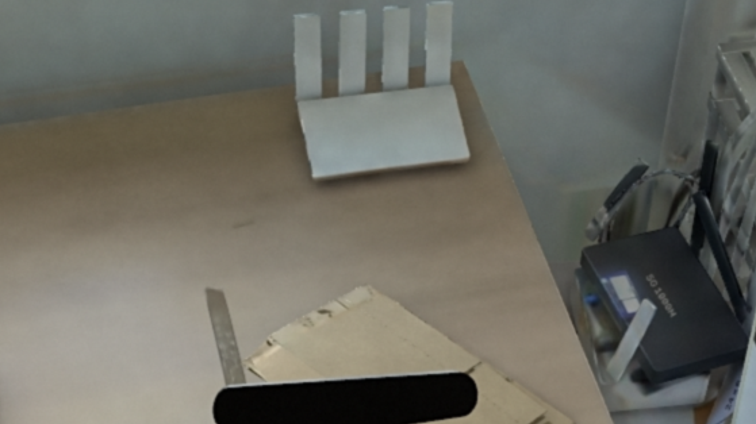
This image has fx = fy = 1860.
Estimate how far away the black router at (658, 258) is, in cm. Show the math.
True span ~ 33.3 cm
Edge pixels: (642, 159), (679, 378)
Span in pixels = sqrt((679 - 642)**2 + (378 - 159)**2) = 222 px
Distance = focal length * true span / span in pixels = 1860 * 33.3 / 222 = 279.0 cm
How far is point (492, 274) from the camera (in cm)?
250.6
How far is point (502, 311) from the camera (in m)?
2.461
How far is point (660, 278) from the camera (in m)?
2.764
